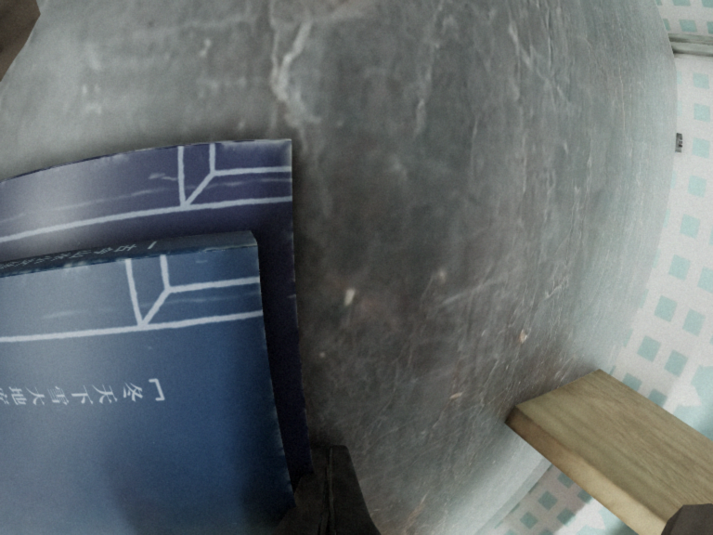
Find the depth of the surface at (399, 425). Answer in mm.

approximately 101 mm

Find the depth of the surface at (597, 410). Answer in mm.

approximately 154 mm

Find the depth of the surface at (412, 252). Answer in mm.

approximately 76 mm

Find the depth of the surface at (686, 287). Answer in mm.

approximately 244 mm

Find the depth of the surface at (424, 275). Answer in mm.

approximately 81 mm

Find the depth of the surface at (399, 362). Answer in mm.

approximately 88 mm

